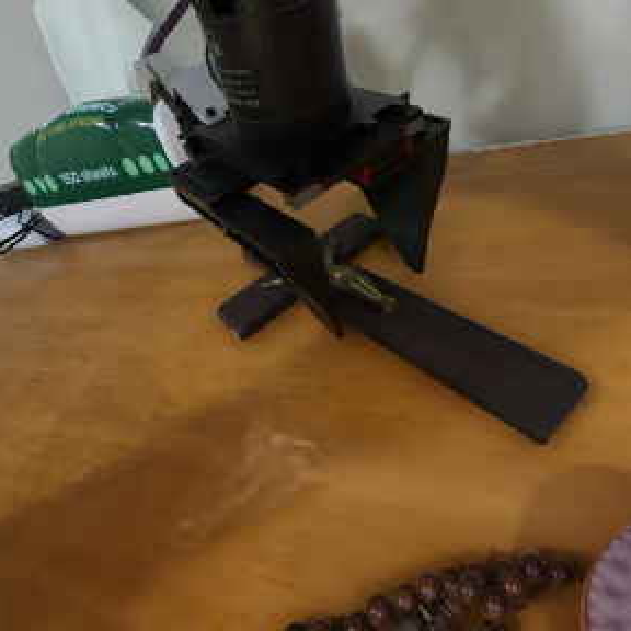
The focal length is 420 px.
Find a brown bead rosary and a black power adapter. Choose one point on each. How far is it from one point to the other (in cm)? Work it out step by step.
Brown bead rosary: at (443, 590), depth ≈ 14.0 cm
Black power adapter: at (5, 193), depth ≈ 51.1 cm
Offset in the image plane ≈ 49.7 cm
Depth offset = 51.1 - 14.0 = 37.1 cm
Straight-line distance = sqrt(offset in the image plane^2 + depth offset^2) = sqrt(49.7^2 + 37.1^2) = 62.0 cm
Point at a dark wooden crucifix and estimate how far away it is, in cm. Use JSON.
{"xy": [469, 356], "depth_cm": 20.5}
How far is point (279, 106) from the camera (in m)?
0.170
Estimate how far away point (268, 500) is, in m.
0.190
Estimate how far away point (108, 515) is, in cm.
20.6
